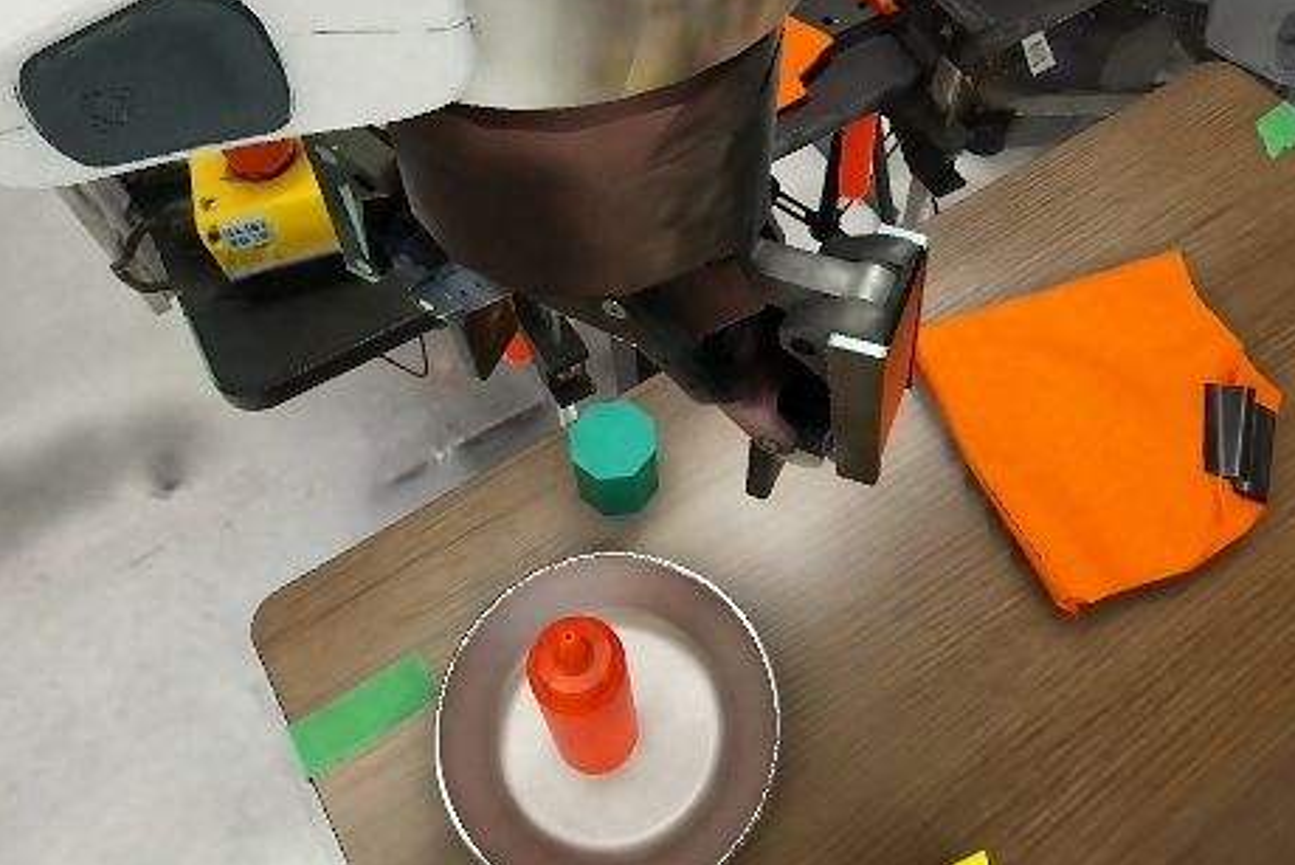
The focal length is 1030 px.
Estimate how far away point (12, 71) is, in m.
0.119
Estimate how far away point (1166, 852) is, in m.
0.397
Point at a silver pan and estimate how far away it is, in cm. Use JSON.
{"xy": [575, 835], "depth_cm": 40.2}
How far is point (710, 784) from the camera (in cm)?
41.0
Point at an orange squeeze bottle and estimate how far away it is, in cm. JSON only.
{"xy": [589, 739], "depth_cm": 37.0}
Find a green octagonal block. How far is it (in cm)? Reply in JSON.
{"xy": [609, 435], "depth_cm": 45.2}
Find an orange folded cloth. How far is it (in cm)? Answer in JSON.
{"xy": [1119, 370], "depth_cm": 49.3}
